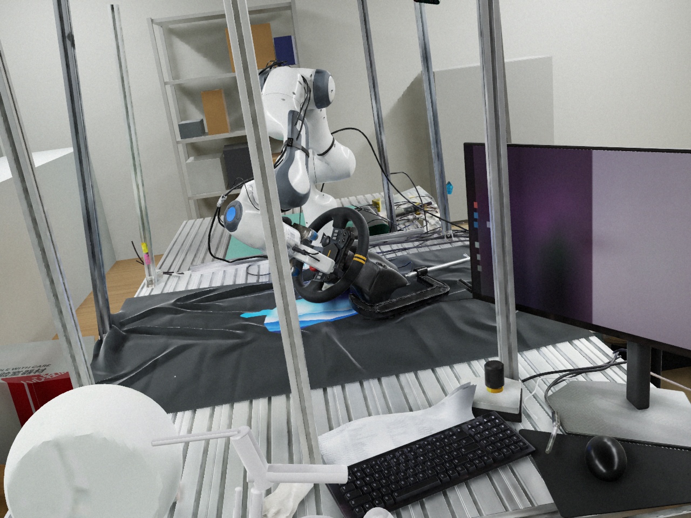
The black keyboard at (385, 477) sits 101.1 centimeters from the camera.
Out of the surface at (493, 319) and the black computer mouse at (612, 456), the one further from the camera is the surface at (493, 319).
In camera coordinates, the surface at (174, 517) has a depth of 101.1 centimeters.
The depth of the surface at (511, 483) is 99.0 centimeters.
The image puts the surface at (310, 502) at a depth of 100.6 centimeters.
